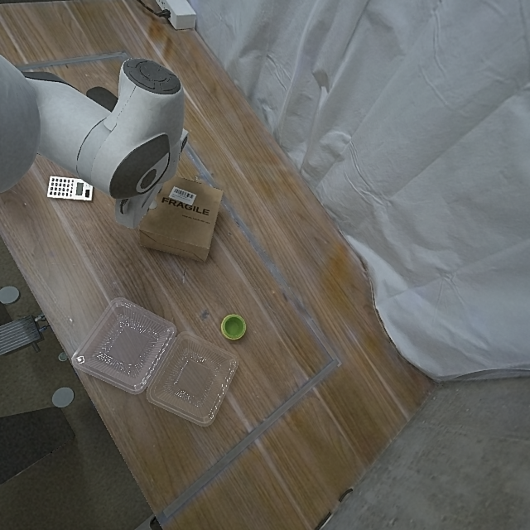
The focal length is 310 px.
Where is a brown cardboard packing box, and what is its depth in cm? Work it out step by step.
Location: (185, 212)
Edge pixels: (170, 253), (189, 180)
Size in the image = √((189 - 170)² + (253 - 180)²) = 75 px
Physical size ≈ 17.3 cm
Depth = focal length · physical size / size in the image = 310 · 17.3 / 75 = 71.5 cm
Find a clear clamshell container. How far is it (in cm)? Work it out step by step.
Location: (141, 343)
Edge pixels: (92, 329), (226, 391)
Size in the image = √((226 - 92)² + (391 - 329)²) = 148 px
Physical size ≈ 28.9 cm
Depth = focal length · physical size / size in the image = 310 · 28.9 / 148 = 60.5 cm
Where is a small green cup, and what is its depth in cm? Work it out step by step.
Location: (236, 327)
Edge pixels: (233, 314), (233, 338)
Size in the image = 338 - 314 = 24 px
Physical size ≈ 5.2 cm
Depth = focal length · physical size / size in the image = 310 · 5.2 / 24 = 67.2 cm
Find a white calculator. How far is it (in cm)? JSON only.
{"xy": [59, 185], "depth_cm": 69.2}
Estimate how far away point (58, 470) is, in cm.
118.5
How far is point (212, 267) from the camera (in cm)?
75.0
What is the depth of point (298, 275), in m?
0.82
